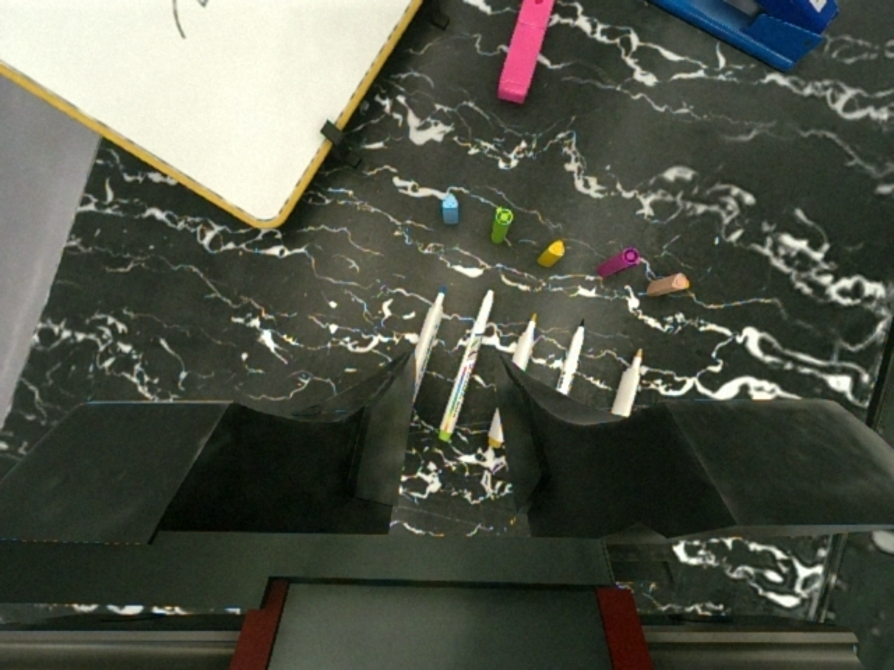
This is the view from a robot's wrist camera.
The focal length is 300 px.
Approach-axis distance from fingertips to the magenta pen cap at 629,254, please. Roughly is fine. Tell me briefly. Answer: 10 cm forward.
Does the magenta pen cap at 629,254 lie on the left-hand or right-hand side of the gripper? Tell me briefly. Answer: Right!
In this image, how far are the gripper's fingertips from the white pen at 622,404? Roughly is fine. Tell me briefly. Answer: Distance is 17 cm.
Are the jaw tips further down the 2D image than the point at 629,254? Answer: Yes.
